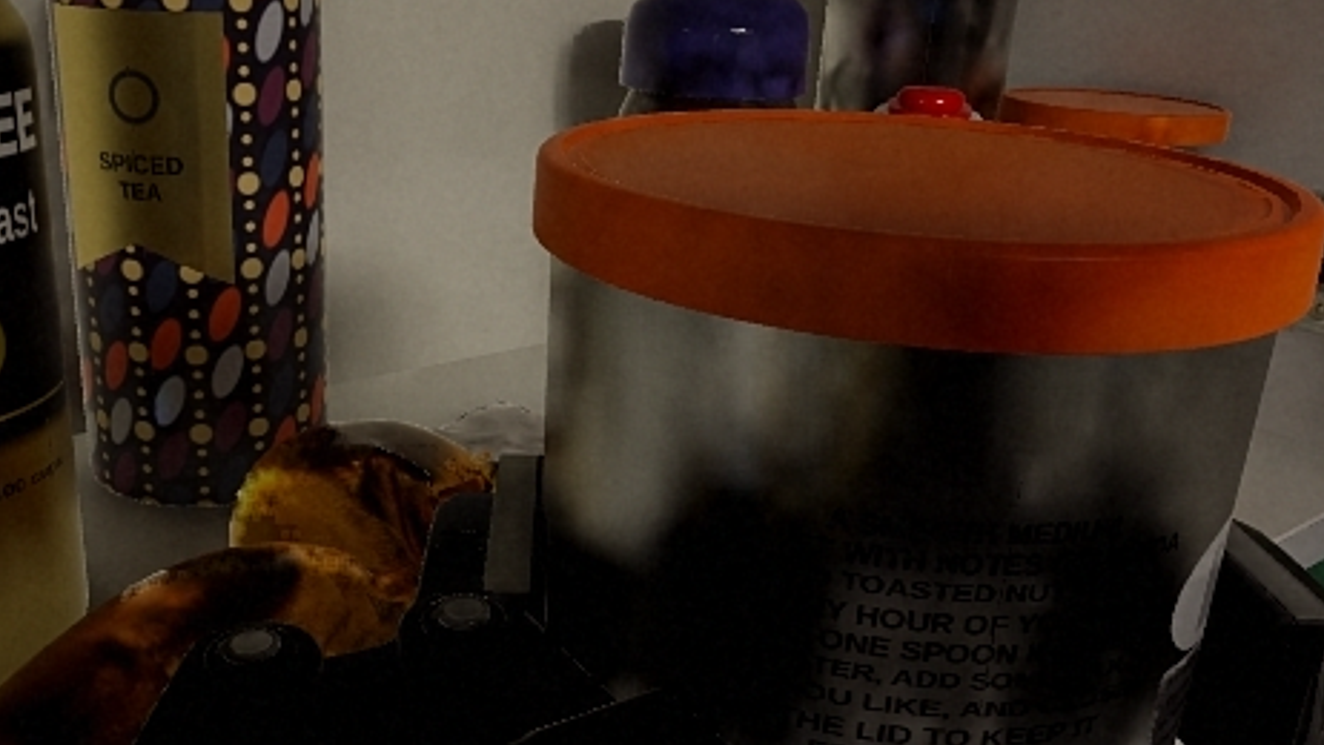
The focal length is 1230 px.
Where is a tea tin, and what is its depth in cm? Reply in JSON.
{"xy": [167, 84], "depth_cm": 32.0}
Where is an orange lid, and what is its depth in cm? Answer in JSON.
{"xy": [1073, 273], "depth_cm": 9.2}
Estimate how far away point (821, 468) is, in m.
0.10
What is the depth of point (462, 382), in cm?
47.3
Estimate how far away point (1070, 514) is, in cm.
10.1
